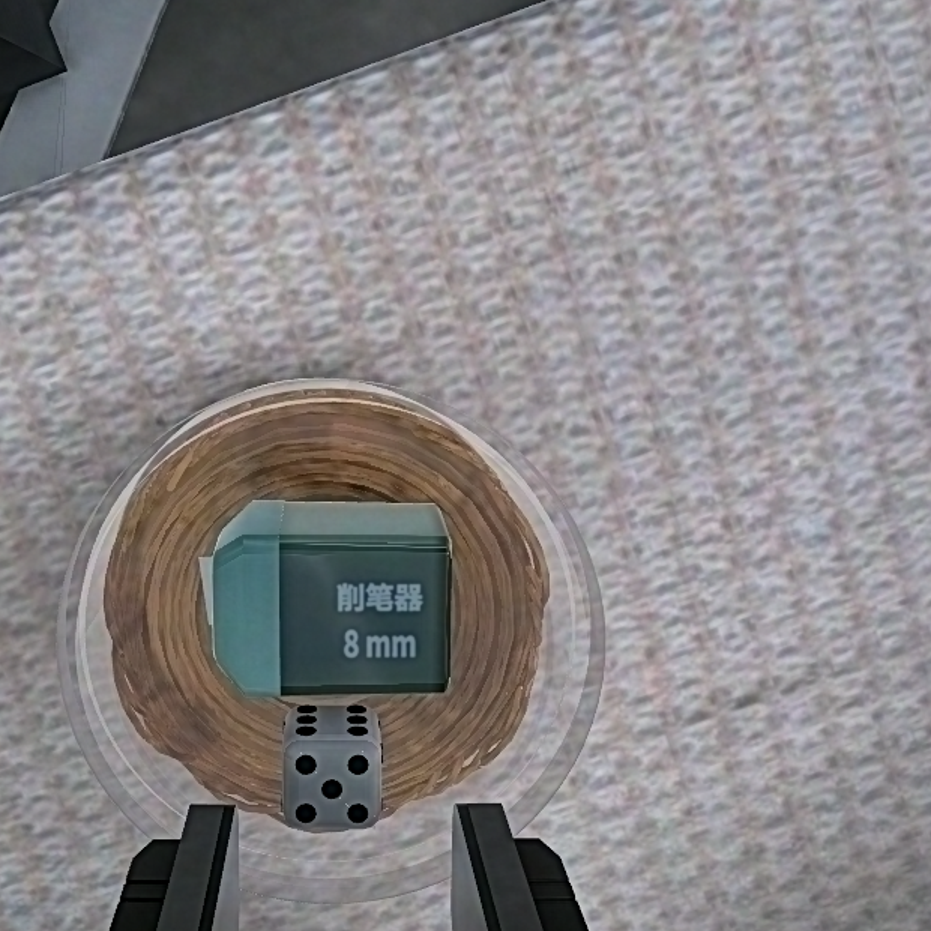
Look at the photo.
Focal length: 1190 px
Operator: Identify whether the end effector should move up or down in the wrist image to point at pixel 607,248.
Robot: up
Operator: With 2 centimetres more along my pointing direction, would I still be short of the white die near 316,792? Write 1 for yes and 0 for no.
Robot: 0
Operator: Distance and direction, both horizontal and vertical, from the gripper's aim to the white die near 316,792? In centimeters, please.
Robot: 0.4 centimetres left, then 0.9 centimetres up
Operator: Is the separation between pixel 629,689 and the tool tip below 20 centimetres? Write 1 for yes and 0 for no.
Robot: 1
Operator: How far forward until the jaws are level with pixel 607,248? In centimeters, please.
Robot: 9.1 centimetres
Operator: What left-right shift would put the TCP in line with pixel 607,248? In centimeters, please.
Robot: 5.5 centimetres right
